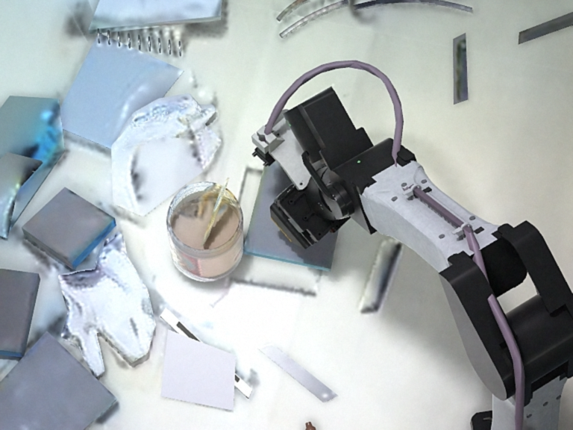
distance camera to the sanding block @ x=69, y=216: 183 cm
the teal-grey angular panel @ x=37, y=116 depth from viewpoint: 189 cm
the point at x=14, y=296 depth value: 180 cm
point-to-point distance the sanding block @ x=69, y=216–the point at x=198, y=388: 24 cm
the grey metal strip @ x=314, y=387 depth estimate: 179 cm
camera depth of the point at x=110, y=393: 178 cm
